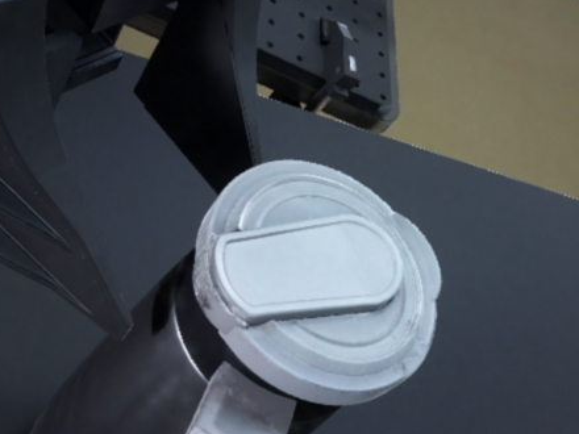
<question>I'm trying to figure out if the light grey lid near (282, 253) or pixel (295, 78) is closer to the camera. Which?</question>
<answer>light grey lid near (282, 253)</answer>
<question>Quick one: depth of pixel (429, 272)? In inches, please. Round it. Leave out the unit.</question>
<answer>11</answer>
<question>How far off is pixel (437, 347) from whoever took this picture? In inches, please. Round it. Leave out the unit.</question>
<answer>23</answer>
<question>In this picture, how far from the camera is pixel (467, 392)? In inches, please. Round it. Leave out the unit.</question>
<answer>23</answer>
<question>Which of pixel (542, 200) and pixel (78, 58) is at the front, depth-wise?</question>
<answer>pixel (78, 58)</answer>
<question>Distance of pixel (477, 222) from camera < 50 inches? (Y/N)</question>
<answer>Y.</answer>
